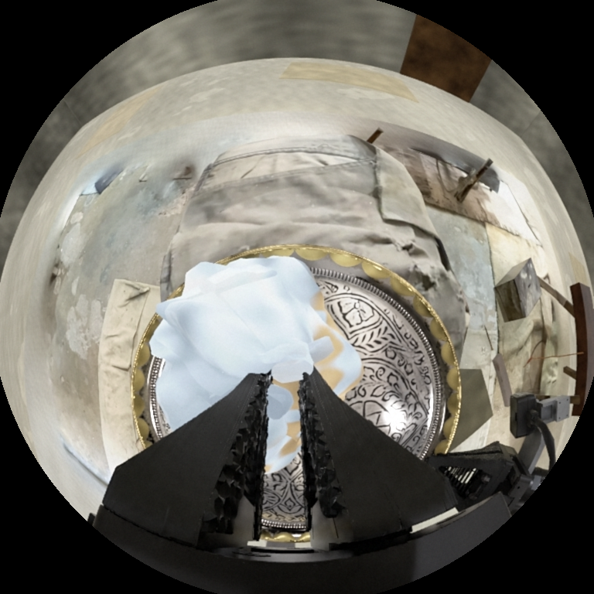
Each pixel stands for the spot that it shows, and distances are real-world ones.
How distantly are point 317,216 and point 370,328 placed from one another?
124 mm

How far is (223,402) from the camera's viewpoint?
1.96 inches

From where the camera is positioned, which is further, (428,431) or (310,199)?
(310,199)

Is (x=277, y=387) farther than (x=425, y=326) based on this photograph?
No

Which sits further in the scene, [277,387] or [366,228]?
[366,228]

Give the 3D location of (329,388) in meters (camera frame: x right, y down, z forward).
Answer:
(0.010, 0.028, 0.061)

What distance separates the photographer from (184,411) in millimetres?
80

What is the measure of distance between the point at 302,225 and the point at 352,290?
0.270 feet

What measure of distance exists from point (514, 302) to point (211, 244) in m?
0.81

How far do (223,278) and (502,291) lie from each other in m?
0.80

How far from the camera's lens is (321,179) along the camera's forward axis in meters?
0.23

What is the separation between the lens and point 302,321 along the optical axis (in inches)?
4.37

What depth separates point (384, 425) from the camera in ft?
0.51

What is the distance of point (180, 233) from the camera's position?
200 mm

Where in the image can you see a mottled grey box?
(522, 298)

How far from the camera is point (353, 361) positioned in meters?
0.11

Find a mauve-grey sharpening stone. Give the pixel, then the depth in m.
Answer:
(500,365), 0.421 m

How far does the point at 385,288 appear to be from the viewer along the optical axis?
167 millimetres

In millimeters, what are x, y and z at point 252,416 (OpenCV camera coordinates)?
(-12, 31, 48)
